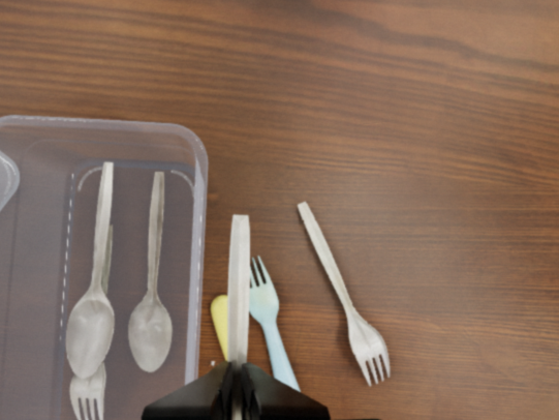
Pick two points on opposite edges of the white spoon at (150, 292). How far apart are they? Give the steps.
Actual span ≈ 13.5 cm
Edge pixels: (150, 208), (150, 372)
Span in the image = 372 − 208 = 164 px
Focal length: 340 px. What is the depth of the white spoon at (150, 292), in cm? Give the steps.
Depth = focal length × actual span / span in the image = 340 × 13.5 / 164 = 28.0 cm
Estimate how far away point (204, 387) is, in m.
0.120
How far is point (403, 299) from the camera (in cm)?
29.7
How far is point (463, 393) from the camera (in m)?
0.296
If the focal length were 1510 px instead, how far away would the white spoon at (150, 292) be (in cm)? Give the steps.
Depth = focal length × actual span / span in the image = 1510 × 13.5 / 164 = 124.3 cm
